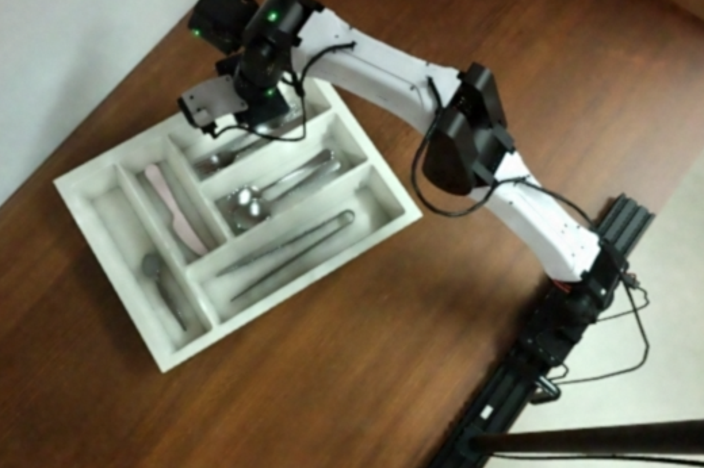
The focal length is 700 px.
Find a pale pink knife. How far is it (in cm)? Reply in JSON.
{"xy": [194, 242], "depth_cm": 104.8}
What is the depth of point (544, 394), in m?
1.01
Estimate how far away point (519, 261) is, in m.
1.06
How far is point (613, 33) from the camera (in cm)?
117.0
